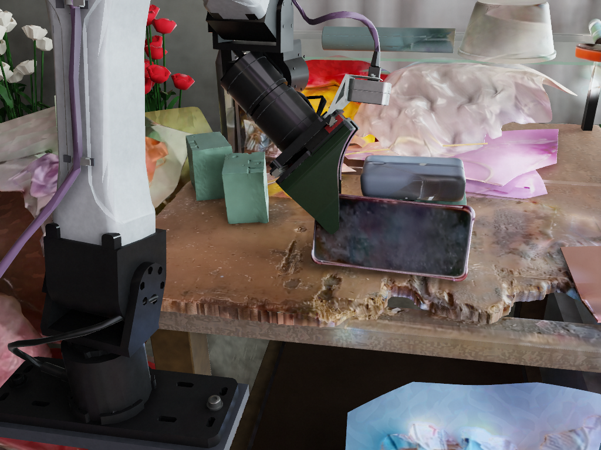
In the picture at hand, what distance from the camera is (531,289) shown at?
25.57 inches

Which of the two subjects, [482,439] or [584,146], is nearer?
[482,439]

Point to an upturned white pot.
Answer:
(500,34)

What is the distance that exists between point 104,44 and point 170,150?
58.0 cm

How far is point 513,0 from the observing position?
0.86 metres

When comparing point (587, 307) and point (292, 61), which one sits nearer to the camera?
point (587, 307)

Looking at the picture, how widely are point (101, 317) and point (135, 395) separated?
6.8 cm

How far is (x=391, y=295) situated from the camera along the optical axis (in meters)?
0.67

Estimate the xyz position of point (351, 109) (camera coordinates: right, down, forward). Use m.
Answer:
(0.085, -0.191, 0.990)

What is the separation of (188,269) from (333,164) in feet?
0.69

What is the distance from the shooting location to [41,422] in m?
0.48

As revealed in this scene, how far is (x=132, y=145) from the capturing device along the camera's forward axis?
0.44m

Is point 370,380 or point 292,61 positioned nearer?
point 292,61

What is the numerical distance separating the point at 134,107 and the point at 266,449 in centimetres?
76.2

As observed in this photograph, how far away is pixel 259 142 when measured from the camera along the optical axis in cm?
99.1

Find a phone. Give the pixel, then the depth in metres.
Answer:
(442, 254), 0.651 metres

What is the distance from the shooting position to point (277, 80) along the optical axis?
64.3cm

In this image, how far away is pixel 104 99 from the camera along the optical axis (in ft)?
1.34

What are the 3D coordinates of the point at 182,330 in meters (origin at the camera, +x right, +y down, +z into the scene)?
(-0.134, 0.120, 0.679)

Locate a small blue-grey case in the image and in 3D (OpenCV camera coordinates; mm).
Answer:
(421, 180), at (132, -49, 654)
